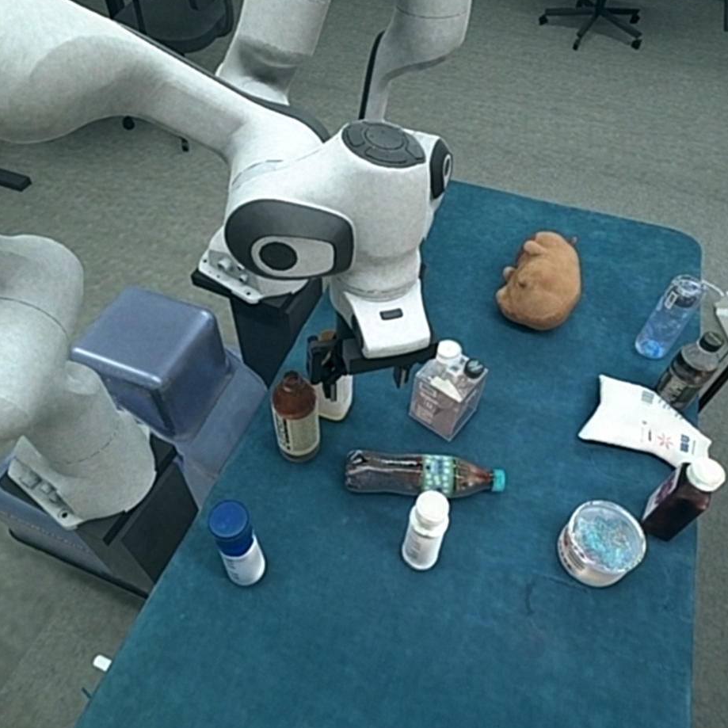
deeper of the clear water bottle at <653, 334> and the brown bottle at <293, 439> ... clear water bottle
front-most of point <267, 173>, the white bag at <665, 437> ... point <267, 173>
the dark bottle at <695, 371> distance from viewpoint (m) ... 0.92
additional distance the brown plush toy at <541, 268> beyond the cola bottle at <395, 466> (m) ... 0.15
3D dist the clear box at <437, 384> to the brown plush toy at <541, 268> (m) ... 0.30
